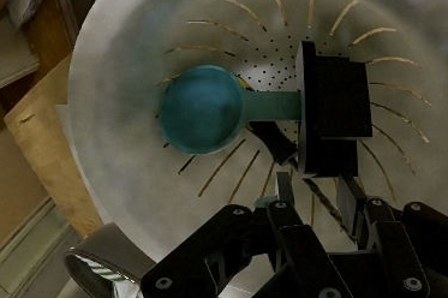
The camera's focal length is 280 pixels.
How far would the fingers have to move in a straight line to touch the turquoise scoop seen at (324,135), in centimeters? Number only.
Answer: 3.3
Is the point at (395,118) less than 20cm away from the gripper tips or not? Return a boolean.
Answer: True
